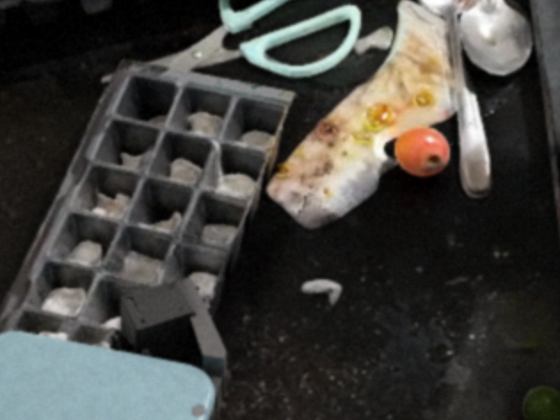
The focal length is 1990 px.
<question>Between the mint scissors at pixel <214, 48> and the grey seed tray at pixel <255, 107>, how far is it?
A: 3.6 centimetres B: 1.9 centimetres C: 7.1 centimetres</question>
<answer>C</answer>
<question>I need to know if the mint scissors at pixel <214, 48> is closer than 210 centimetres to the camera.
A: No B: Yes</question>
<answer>B</answer>
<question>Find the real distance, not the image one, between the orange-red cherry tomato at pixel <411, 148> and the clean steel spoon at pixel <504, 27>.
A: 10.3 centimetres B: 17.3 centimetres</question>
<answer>A</answer>
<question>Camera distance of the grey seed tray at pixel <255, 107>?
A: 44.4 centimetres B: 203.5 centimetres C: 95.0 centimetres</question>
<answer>C</answer>
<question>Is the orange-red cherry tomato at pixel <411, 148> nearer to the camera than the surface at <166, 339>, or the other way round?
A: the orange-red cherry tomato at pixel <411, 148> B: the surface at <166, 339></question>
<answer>B</answer>
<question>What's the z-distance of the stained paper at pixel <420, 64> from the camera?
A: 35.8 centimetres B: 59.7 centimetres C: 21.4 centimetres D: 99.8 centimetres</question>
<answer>D</answer>
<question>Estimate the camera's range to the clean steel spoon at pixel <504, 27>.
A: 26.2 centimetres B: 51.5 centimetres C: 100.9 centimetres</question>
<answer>C</answer>
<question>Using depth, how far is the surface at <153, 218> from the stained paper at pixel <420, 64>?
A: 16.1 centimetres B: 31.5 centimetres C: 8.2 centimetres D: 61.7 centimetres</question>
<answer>A</answer>
